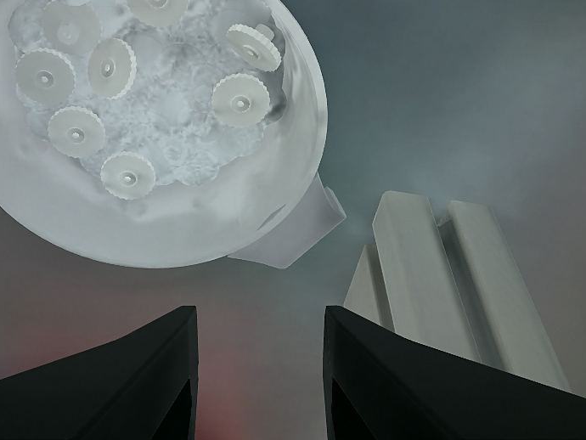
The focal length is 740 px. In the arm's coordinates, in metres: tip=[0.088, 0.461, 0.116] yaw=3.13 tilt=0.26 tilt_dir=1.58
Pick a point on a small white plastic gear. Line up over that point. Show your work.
Small white plastic gear: at (237, 98)
Going straight down, the gripper lands at: (256, 103)
Error right in the image ≈ -0.005 m
Error up in the image ≈ 0.002 m
Image right, in the arm's axes = (cos(yaw), sin(yaw)) = (cos(3.13), sin(3.13)) = (-1.000, 0.012)
Image up, in the arm's axes = (-sin(yaw), cos(yaw)) = (-0.012, -1.000)
Move = error right × image right + error up × image up = -0.005 × (-1.000, 0.012) + 0.002 × (-0.012, -1.000) = (0.005, -0.002) m
Goal = tip + move = (0.088, 0.461) + (0.005, -0.002) = (0.093, 0.459) m
Length of the move = √(0.005² + (-0.002)²) = 0.005 m
Already lined up (within 0.02 m)? 0.005 < 0.02, so yes
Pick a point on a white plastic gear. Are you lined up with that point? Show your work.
White plastic gear: at (70, 137)
Going straight down, the gripper lands at: (256, 103)
Error right in the image ≈ -0.052 m
Error up in the image ≈ -0.011 m
Image right, in the arm's axes = (cos(yaw), sin(yaw)) = (cos(3.13), sin(3.13)) = (-1.000, 0.012)
Image up, in the arm's axes = (-sin(yaw), cos(yaw)) = (-0.012, -1.000)
Move = error right × image right + error up × image up = -0.052 × (-1.000, 0.012) + (-0.011) × (-0.012, -1.000) = (0.052, 0.010) m
Goal = tip + move = (0.088, 0.461) + (0.052, 0.010) = (0.140, 0.471) m
Length of the move = √(0.052² + 0.010²) = 0.053 m
Lined up (within 0.02 m)? 0.053 ≥ 0.02, so no
